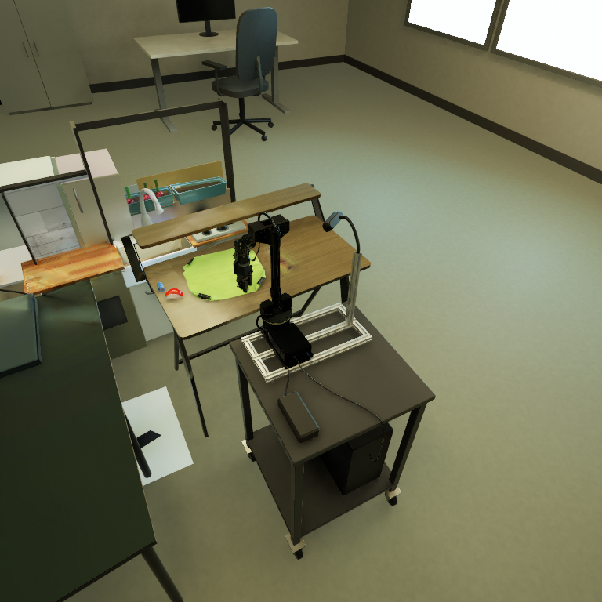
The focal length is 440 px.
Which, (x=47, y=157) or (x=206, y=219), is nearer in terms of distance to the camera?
(x=206, y=219)

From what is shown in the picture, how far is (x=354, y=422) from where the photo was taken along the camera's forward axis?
121.6cm

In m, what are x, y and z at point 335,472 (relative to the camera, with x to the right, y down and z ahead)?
(0.126, 0.634, 1.623)

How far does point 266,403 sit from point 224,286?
533 mm

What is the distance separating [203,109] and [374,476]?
1716 mm

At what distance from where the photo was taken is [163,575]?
127.1 centimetres

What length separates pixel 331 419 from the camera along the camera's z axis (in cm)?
122.2

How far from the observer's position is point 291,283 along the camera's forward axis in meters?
1.642

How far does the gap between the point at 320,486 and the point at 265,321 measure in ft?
2.398

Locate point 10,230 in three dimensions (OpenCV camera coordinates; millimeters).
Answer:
(-1419, -343, 2142)

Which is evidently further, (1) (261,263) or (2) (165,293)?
(1) (261,263)

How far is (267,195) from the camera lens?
1.875 meters

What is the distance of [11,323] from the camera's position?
153.8 cm

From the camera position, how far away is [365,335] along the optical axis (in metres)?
1.432

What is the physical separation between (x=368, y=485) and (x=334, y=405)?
23.16 inches

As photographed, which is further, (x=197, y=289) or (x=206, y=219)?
(x=206, y=219)

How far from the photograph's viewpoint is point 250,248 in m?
1.360

